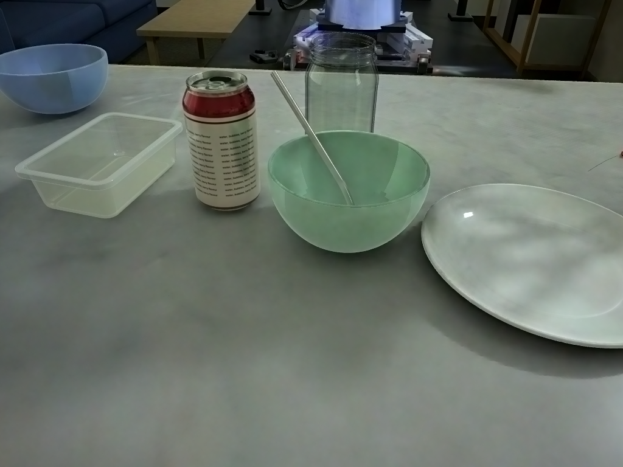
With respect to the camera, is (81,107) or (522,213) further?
(81,107)

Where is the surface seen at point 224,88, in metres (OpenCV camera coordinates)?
(-0.076, -0.126, 0.412)

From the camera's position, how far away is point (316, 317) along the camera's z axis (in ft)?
1.163

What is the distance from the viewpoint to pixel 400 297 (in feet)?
1.224

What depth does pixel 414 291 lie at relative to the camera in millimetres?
379

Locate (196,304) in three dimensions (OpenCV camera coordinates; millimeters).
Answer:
(-88, 55, 364)

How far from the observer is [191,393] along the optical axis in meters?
0.300

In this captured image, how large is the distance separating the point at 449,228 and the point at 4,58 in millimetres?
645

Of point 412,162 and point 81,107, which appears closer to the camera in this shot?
point 412,162

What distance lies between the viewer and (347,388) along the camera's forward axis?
0.305m

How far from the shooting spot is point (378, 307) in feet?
1.193

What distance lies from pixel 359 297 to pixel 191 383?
5.54 inches

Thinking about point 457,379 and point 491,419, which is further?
point 457,379

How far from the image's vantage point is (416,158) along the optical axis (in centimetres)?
42.2

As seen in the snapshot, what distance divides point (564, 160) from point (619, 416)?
0.356 metres

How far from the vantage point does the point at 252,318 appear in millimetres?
353

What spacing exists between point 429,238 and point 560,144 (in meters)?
0.313
